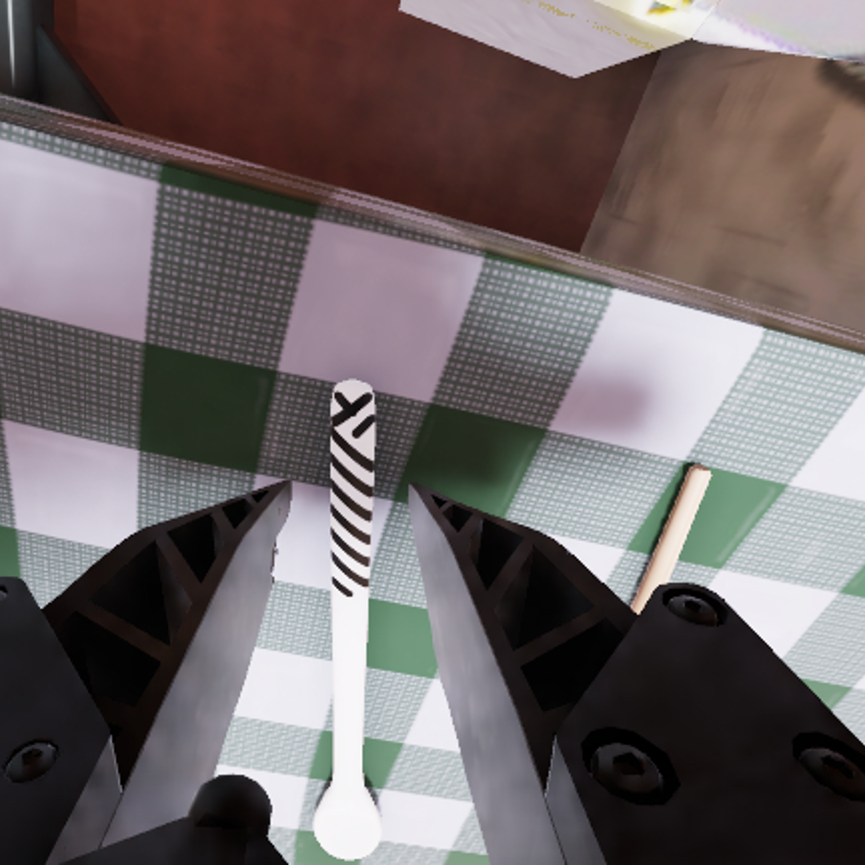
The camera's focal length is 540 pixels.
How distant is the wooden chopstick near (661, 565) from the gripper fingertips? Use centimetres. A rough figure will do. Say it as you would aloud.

eight centimetres

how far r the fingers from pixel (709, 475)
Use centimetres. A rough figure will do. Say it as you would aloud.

eight centimetres

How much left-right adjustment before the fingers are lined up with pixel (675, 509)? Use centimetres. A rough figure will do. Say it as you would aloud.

eight centimetres right

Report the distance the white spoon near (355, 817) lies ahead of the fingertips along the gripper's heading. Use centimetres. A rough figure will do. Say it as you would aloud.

two centimetres

